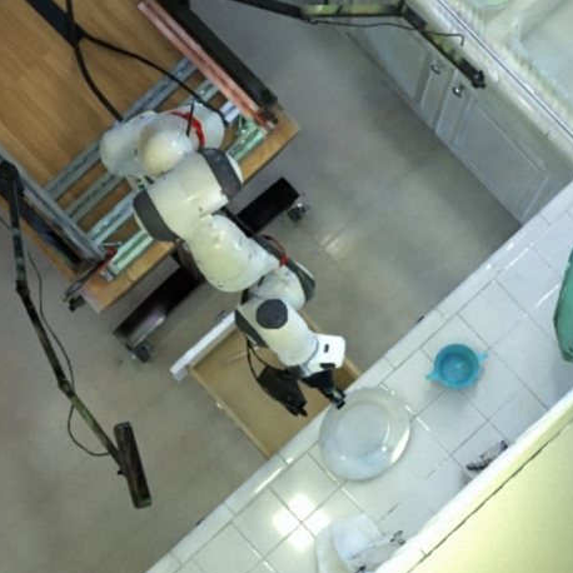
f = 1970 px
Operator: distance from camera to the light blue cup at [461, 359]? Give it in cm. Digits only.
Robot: 430
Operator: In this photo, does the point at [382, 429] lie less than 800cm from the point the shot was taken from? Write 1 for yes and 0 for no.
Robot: 1
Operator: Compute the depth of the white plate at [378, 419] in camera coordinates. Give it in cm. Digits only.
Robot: 424
